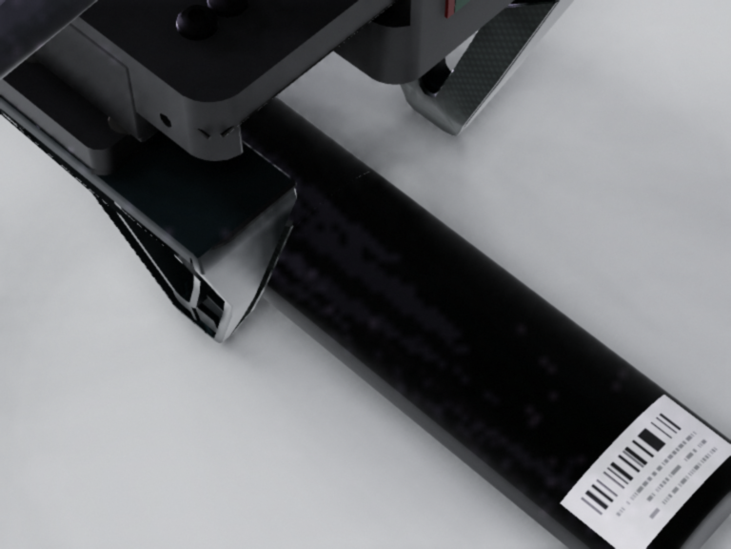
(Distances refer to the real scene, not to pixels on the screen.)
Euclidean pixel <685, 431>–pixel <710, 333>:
3.3 centimetres
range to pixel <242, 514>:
30.4 centimetres
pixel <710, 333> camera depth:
33.0 centimetres
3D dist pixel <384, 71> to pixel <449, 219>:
8.8 centimetres
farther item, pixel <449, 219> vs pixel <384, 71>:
pixel <449, 219>
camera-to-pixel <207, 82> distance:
22.7 centimetres
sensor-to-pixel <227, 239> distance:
24.5 centimetres
